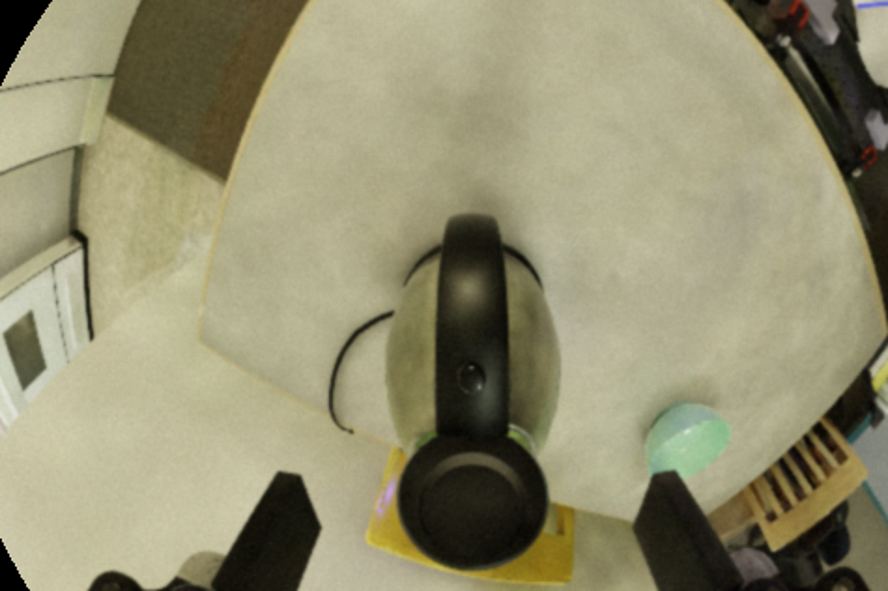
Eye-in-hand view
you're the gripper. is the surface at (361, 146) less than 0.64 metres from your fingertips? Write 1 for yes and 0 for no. 1
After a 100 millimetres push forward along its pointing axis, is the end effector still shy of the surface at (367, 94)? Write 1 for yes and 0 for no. 1
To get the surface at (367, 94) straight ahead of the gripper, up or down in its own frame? up
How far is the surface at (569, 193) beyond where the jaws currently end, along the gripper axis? about 29.5 centimetres
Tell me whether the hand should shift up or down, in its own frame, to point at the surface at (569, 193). up
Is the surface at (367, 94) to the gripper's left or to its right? left
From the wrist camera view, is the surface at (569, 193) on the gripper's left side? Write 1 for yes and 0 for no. 0
